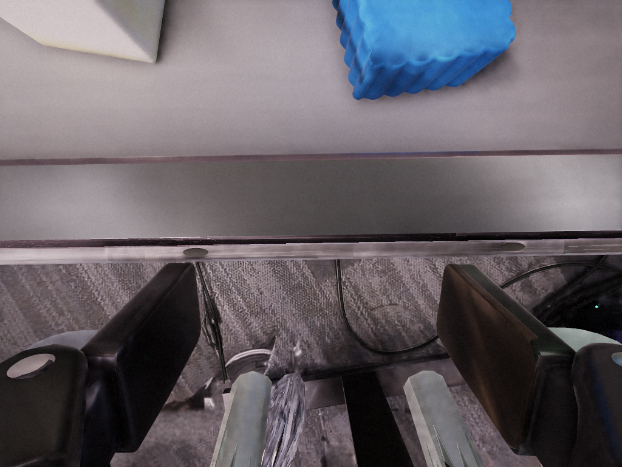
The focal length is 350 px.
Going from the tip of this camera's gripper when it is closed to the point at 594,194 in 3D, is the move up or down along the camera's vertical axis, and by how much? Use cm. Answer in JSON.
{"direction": "up", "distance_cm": 2.2}

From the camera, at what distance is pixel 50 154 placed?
0.139m

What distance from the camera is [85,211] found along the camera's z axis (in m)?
0.067

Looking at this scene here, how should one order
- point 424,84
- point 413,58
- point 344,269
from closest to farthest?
point 413,58, point 424,84, point 344,269

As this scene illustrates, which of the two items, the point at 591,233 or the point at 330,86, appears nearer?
the point at 591,233

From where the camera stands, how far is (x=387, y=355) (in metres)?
0.821

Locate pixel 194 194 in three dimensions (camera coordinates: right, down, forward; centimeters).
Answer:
(-2.2, -0.7, 6.7)

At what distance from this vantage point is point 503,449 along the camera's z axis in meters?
0.828

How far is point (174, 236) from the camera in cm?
6.7

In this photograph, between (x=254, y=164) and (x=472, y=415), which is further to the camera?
(x=472, y=415)

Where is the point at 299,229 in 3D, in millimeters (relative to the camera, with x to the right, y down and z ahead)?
(-2, -1, 67)

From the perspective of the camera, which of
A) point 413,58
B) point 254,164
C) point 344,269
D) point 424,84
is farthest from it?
point 344,269

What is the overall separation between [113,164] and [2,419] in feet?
0.146

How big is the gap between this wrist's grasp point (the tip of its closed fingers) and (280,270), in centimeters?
72.5

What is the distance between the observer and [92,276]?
81.7 centimetres

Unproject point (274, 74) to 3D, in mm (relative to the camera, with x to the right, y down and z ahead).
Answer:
(-14, -62, 137)

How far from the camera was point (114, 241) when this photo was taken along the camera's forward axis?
6.8cm

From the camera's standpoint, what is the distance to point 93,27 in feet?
0.374

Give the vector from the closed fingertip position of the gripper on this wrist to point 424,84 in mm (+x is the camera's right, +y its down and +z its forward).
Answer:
(39, -68, 29)

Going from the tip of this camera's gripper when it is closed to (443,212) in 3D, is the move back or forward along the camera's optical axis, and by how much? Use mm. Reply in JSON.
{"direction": "back", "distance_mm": 31}

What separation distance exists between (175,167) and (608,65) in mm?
168

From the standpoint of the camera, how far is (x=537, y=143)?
0.453ft

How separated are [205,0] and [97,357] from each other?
138mm

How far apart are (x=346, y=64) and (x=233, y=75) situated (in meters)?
0.044

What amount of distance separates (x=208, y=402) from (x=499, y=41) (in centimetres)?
90.3

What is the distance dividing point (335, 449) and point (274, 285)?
0.417 metres

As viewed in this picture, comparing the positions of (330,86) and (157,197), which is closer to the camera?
(157,197)
